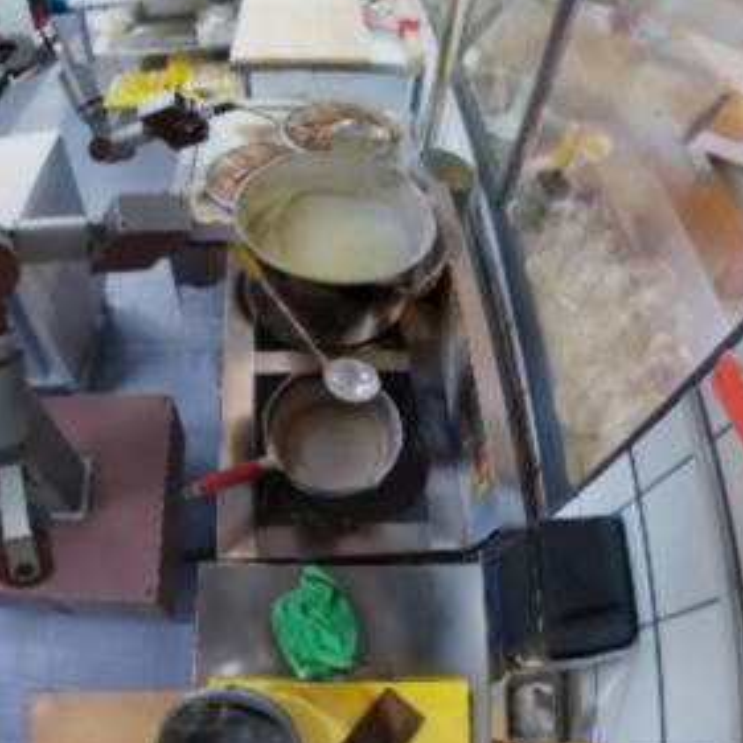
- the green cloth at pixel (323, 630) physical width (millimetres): 118
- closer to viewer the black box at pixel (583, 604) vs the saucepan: black box
